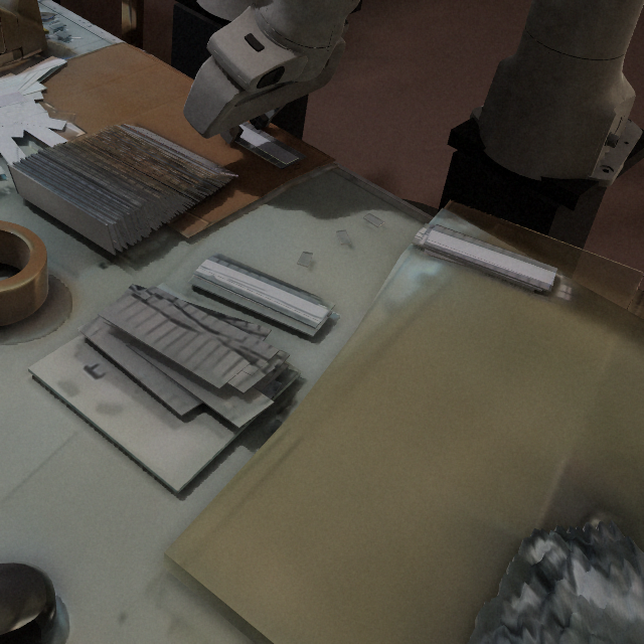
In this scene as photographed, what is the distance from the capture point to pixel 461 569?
2.286 feet

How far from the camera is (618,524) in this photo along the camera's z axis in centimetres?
74.7

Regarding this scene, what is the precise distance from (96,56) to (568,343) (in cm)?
66.3

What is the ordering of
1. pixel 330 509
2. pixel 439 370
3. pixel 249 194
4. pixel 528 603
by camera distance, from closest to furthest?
1. pixel 528 603
2. pixel 330 509
3. pixel 439 370
4. pixel 249 194

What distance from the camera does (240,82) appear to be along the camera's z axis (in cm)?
94.9

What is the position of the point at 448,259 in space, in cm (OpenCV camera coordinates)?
(12.2, -6.1, 96.7)

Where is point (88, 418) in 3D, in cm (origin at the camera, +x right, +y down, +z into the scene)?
(-17.8, 7.3, 76.6)

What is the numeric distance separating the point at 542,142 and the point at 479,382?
0.36 metres

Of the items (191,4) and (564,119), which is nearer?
(564,119)

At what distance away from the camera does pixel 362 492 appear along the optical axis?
28.98 inches

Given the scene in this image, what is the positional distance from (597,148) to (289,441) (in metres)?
0.54

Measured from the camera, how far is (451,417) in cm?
80.8

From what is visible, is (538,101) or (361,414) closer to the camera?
(361,414)

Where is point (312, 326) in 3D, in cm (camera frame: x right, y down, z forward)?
(-0.8, 0.4, 87.8)

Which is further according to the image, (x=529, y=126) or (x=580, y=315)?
(x=529, y=126)

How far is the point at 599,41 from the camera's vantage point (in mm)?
1015

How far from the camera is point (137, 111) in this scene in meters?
1.11

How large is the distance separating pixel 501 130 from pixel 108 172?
0.44 m

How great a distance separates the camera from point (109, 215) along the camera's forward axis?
0.90m

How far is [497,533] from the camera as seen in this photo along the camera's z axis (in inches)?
28.53

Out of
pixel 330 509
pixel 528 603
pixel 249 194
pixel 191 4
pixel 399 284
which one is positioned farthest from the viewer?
pixel 191 4

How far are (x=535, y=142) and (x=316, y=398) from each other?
45.1 centimetres

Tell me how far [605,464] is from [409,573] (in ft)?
0.67
